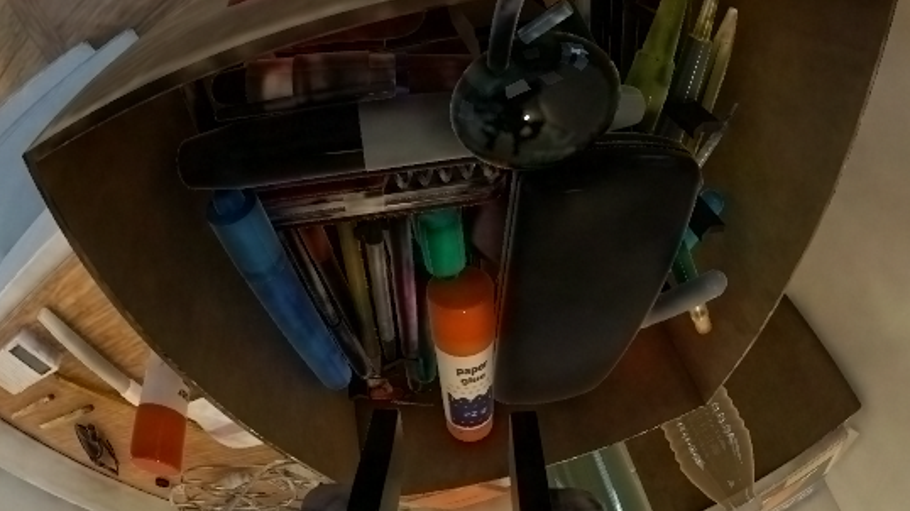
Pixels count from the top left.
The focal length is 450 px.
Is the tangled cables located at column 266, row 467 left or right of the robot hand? left
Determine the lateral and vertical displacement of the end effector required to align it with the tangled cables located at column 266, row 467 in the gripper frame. left: 195 mm; down: 249 mm
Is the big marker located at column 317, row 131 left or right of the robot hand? left
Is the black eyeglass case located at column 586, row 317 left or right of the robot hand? right
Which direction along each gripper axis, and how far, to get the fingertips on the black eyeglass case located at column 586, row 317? right: 45 mm; up: 12 mm; forward: 43 mm
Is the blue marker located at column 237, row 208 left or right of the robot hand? left
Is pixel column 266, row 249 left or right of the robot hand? left
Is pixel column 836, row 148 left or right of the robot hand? right
